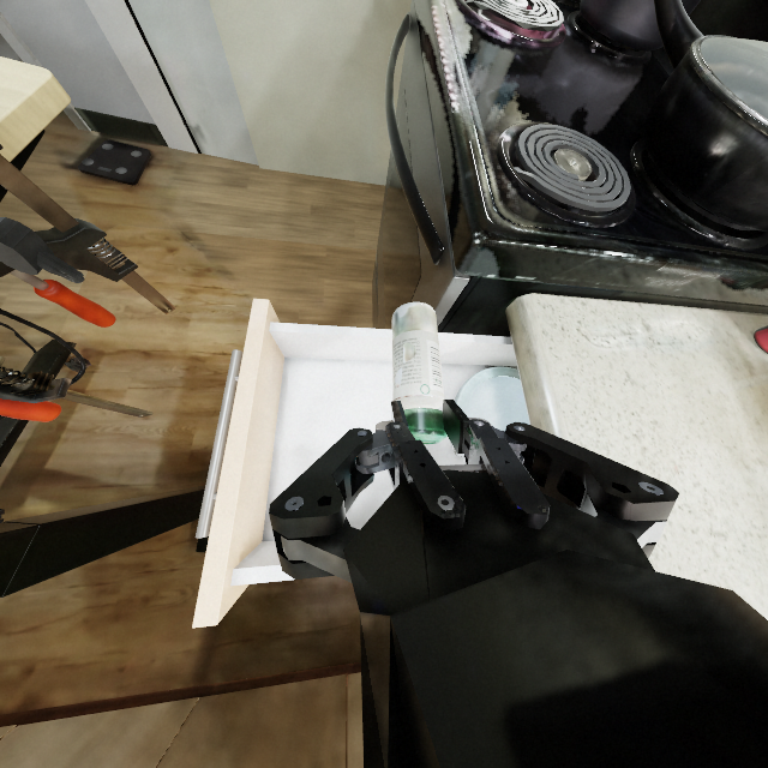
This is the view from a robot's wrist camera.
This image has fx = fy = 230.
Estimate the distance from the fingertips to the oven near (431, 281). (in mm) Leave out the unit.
239
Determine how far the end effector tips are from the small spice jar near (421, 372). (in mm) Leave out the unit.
29
